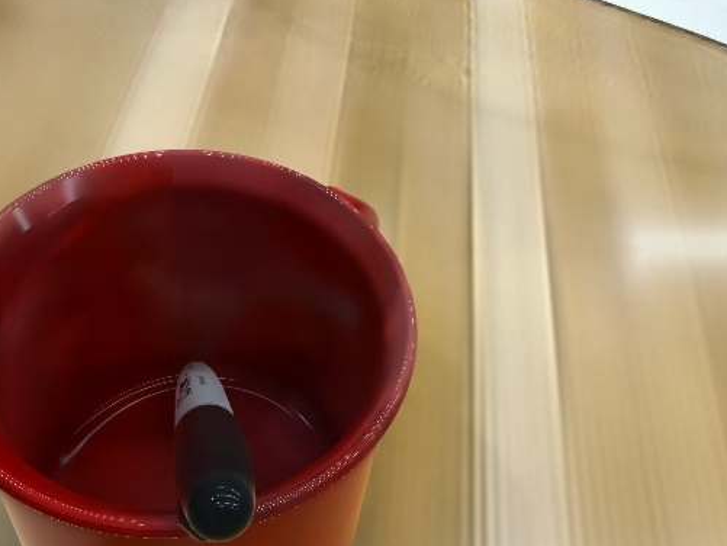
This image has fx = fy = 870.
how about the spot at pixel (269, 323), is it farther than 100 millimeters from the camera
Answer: Yes.
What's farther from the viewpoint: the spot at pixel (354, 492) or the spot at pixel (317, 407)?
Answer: spot at pixel (317, 407)
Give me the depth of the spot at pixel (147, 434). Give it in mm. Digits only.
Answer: 233
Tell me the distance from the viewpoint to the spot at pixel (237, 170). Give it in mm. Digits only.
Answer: 193
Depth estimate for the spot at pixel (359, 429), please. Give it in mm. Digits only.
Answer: 155
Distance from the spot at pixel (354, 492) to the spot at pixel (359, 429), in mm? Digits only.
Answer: 29
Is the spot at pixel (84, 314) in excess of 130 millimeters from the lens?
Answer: Yes.
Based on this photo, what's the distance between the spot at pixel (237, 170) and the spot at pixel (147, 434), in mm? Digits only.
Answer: 82
